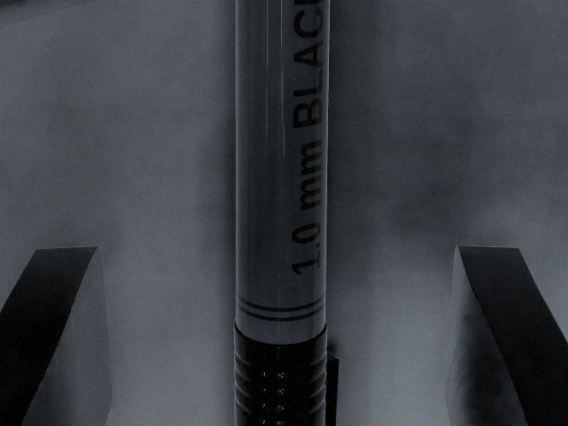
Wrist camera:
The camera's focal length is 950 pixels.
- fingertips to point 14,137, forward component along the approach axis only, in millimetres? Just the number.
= 20
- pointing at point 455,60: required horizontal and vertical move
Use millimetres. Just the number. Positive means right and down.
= [23, -26]
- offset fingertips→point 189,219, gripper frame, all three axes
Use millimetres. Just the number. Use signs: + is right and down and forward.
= [-12, -3, 20]
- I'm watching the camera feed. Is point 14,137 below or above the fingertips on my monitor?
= above
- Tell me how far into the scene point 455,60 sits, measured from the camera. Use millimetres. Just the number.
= 124
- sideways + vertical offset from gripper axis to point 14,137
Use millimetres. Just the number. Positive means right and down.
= [-35, -15]
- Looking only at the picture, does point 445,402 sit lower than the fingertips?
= yes
